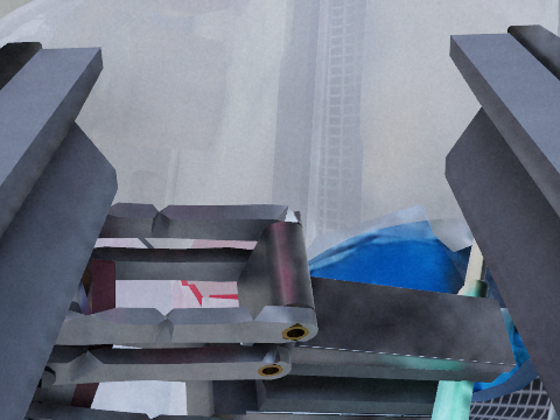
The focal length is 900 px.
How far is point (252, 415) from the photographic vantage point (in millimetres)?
245

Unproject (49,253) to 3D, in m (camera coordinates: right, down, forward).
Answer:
(-0.023, 0.004, 0.092)

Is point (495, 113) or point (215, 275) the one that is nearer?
point (495, 113)

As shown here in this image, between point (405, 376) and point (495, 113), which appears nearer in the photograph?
point (495, 113)

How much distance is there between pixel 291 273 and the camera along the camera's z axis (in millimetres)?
201

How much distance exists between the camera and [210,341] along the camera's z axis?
196mm

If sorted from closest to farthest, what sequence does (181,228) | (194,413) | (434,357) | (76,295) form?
(76,295)
(181,228)
(434,357)
(194,413)

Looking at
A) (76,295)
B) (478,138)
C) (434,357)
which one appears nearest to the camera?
(478,138)

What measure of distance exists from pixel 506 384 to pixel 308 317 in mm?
153

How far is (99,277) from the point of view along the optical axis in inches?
8.22

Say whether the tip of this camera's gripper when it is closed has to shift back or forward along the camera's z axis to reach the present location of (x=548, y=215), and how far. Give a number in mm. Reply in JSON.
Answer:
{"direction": "back", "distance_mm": 33}

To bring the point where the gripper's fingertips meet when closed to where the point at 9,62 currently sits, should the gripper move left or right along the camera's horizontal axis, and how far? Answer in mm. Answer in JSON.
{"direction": "left", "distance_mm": 31}

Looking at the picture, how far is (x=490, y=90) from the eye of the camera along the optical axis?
0.09 m

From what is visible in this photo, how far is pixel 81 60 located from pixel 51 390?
12.9 centimetres

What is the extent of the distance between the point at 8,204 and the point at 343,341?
0.15 m

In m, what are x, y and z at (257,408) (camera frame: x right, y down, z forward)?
(-0.006, 0.054, 0.244)

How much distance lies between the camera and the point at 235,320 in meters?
0.19

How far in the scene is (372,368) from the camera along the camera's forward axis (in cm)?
23.0

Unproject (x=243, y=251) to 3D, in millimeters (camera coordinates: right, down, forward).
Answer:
(-9, 10, 224)

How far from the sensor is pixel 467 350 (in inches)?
9.21

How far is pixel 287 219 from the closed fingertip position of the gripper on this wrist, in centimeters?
9.3

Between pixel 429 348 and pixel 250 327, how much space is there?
0.06 m

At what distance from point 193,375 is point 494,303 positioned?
0.293ft

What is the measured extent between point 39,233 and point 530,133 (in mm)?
49

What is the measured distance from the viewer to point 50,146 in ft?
0.29

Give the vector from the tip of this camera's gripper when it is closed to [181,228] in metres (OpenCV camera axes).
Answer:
(-0.023, 0.018, 0.088)

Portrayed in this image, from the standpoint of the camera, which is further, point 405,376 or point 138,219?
point 405,376
